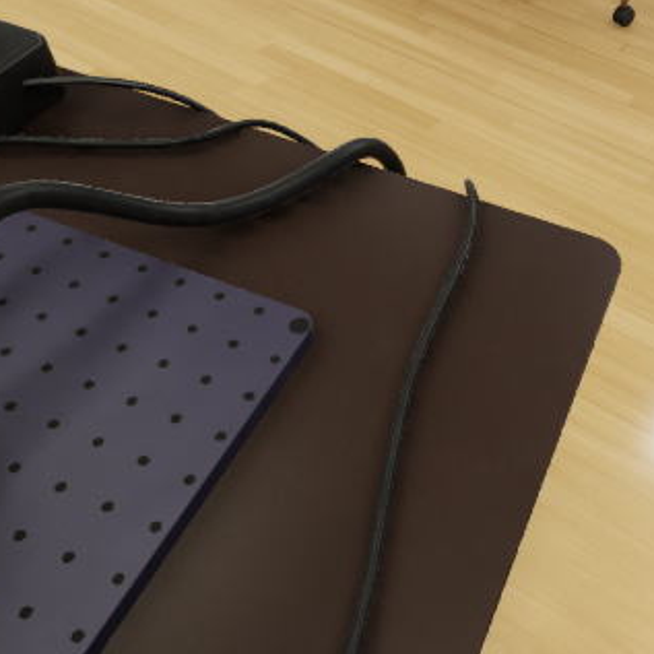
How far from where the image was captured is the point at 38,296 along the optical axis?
1.509ft

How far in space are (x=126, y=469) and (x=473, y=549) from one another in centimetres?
16.8

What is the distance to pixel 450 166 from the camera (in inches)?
65.76

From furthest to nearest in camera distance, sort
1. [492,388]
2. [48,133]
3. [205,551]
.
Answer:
1. [48,133]
2. [492,388]
3. [205,551]

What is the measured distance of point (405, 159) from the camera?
5.557ft

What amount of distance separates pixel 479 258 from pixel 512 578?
752 mm

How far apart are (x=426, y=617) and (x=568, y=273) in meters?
0.228

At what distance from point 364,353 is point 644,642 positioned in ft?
2.697

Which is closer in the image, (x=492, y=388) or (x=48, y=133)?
(x=492, y=388)

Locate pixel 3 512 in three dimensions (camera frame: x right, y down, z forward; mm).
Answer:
(-137, 83, 379)

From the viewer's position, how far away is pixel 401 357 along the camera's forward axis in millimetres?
423

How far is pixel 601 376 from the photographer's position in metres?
1.270

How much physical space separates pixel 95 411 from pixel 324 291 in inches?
5.42

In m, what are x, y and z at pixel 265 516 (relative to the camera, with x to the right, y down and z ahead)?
(-0.024, 0.091, 0.374)

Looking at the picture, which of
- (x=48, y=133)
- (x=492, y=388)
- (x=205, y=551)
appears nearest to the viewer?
(x=205, y=551)

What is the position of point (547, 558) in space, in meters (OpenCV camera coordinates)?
(0.337, 0.349, 1.077)

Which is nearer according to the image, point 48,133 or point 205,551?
point 205,551

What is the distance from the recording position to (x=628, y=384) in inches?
49.33

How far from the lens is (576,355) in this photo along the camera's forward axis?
1.345 feet

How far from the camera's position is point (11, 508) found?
0.379 meters

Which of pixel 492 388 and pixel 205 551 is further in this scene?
pixel 492 388

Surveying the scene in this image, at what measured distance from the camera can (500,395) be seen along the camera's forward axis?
0.400 meters

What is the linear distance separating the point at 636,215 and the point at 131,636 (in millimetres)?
1451
